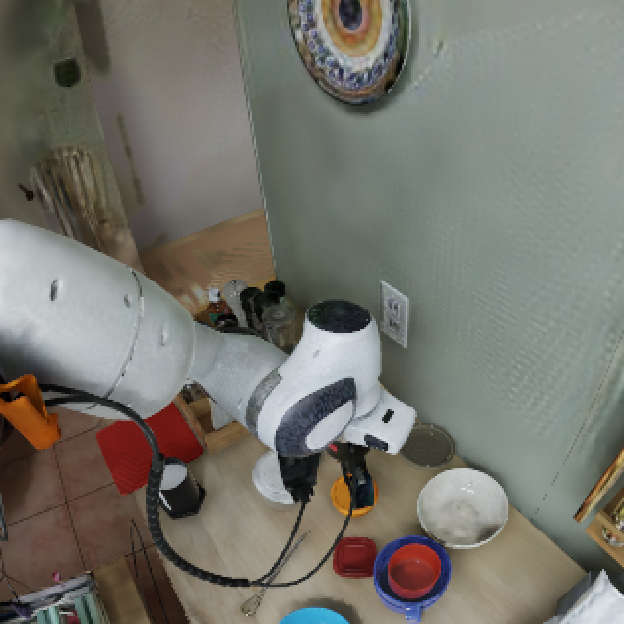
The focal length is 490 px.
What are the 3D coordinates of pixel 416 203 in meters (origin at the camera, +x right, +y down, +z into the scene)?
(0.148, -0.151, 0.666)

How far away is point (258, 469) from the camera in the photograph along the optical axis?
29.38 inches

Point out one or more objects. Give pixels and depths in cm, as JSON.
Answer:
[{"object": "small grey dish", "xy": [430, 449], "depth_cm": 83.6}]

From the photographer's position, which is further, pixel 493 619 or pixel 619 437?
pixel 493 619

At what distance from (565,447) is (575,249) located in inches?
11.45

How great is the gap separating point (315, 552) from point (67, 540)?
143.0 cm

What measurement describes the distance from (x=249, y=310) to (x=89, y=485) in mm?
1371

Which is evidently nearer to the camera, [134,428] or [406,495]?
[406,495]

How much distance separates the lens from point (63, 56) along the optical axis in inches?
61.32

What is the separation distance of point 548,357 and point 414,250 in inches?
10.17

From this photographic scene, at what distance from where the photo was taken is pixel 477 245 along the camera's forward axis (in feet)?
1.958

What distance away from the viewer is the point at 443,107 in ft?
1.764

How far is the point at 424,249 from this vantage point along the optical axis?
2.281 feet

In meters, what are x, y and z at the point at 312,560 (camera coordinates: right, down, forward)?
(0.003, 0.391, 0.702)

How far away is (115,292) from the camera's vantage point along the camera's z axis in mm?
280

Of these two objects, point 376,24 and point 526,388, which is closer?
point 376,24

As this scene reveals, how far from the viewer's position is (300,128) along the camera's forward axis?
2.771ft

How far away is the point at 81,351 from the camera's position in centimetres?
25.8
